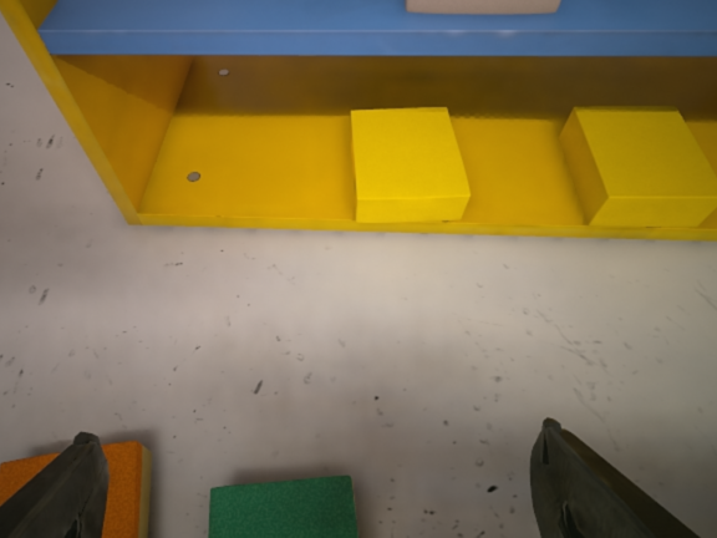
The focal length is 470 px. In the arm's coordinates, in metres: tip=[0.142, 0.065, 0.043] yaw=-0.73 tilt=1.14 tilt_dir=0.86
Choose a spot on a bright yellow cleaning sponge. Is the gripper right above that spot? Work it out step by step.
Bright yellow cleaning sponge: at (657, 167)
Going straight down, the gripper lands at: (329, 515)
Gap right in the image ≈ 0.211 m
Gap up in the image ≈ 0.185 m
Image right, in the arm's axes = (cos(yaw), sin(yaw)) = (cos(-0.73), sin(-0.73)) = (0.745, -0.667)
Image up, in the arm's axes = (-sin(yaw), cos(yaw)) = (0.667, 0.745)
Move = gap right · image right + gap up · image up = 0.211 · (0.745, -0.667) + 0.185 · (0.667, 0.745) = (0.281, -0.003) m
Target = tip + move = (0.142, 0.065) + (0.281, -0.003) = (0.423, 0.062) m
Distance to move = √(0.281² + (-0.003)²) = 0.281 m
Lined up (within 0.02 m)? 0.281 ≥ 0.02, so no
